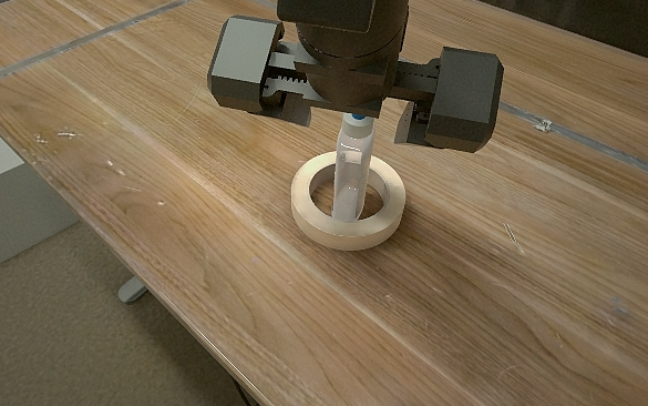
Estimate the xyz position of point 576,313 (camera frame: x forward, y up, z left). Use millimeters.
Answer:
(381, -97, -223)

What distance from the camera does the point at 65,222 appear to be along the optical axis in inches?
57.72

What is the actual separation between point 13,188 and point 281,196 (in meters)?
1.205

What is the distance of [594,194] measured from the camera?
18.67 inches

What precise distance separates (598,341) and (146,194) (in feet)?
1.474

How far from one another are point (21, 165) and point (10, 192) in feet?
0.314

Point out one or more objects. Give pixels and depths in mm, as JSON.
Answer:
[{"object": "glue bottle", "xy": [353, 189], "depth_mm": 392}]

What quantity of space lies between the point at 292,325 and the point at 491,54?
10.08 inches

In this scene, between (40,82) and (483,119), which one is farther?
(40,82)

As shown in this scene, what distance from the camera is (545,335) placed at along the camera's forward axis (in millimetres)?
367

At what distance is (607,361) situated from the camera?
0.354 meters

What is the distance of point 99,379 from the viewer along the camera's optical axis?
45.70 inches

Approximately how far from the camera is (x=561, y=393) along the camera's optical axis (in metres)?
0.337

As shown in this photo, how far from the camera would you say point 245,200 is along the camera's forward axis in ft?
1.487

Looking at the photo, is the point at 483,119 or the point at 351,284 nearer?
the point at 483,119

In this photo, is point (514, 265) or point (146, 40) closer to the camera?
point (514, 265)

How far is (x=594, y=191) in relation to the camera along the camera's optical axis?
0.477 meters

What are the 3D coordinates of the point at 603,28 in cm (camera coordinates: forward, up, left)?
(69.0, 28.0, -44.7)
